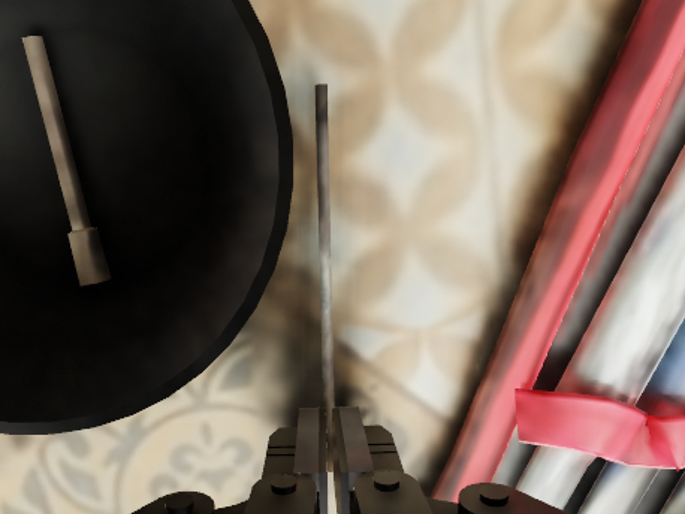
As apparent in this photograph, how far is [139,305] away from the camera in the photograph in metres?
0.14

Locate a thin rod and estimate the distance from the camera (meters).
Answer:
(323, 135), 0.143 meters

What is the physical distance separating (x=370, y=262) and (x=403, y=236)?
10 millimetres

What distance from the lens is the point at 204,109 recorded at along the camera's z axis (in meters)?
0.14

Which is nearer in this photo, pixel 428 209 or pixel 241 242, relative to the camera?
pixel 241 242

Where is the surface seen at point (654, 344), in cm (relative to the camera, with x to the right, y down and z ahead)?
(7.1, 2.0, 14.4)

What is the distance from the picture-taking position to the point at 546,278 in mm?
146

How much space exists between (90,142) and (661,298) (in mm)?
136

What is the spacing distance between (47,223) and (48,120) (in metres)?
0.02

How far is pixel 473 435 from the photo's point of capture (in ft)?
0.50

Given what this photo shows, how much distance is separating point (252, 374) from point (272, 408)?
0.01m

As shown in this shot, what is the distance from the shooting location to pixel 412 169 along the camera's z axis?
0.496ft

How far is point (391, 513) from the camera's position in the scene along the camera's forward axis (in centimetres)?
10.2

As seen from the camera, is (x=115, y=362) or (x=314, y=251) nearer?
(x=115, y=362)

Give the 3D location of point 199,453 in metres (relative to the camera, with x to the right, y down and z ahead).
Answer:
(-0.038, 0.052, 0.160)

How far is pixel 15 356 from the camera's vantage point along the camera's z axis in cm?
12.9

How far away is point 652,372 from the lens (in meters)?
0.15
